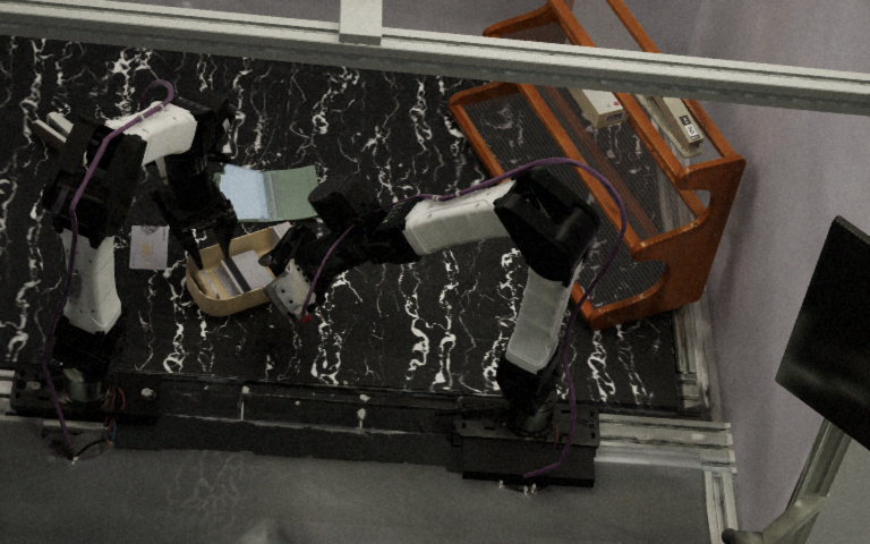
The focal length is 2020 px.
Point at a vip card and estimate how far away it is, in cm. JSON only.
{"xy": [146, 251], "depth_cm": 297.4}
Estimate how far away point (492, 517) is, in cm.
273.1
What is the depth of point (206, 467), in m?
2.731
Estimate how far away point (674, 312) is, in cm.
303.5
